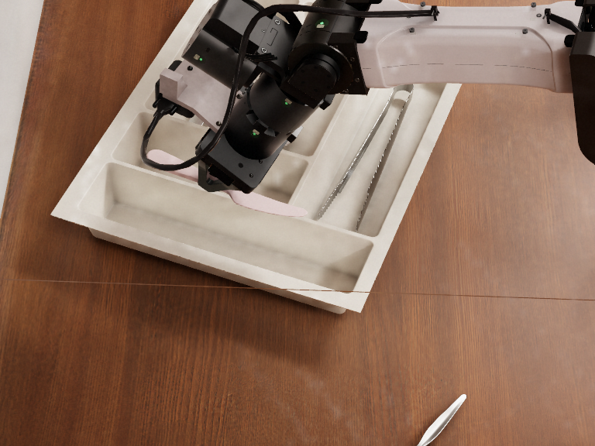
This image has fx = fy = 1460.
What's nearer the camera in this picture, point (548, 66) or the pale pink knife at (273, 208)?
point (548, 66)
How far from the camera would you say point (576, 220) is? No need to be exact.
1.6 m
How do point (74, 68) and point (530, 415) compare, which is closer to the camera?
point (530, 415)
Could you estimate how far point (111, 308) is from the camera? No need to be exact.
1.5 m
Please estimate how far the pale pink knife at (273, 208) lies from point (548, 66). No need to be exact.
0.4 m
please estimate depth for point (428, 436)
No need to be exact.
1.4 m
Give me the range from the camera to point (197, 407). No need to be exact.
1.4 m
Find the real distance, not the image one, between point (530, 415) and point (74, 68). No need to be exact.
0.7 m
